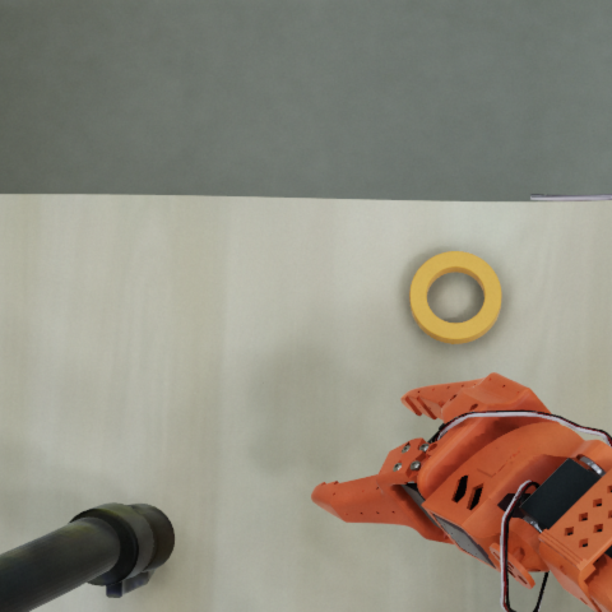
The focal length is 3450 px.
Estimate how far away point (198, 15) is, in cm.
243.0
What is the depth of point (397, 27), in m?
2.422
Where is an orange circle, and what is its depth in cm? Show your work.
Position in the image: (418, 302)
Edge pixels: (455, 251), (455, 343)
Span in the image = 343 - 251 = 92 px
Actual span ≈ 4.3 cm
Distance from the camera = focal length × actual span / span in the image = 3450 × 4.3 / 92 = 161.2 cm
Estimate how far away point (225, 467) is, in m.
1.579
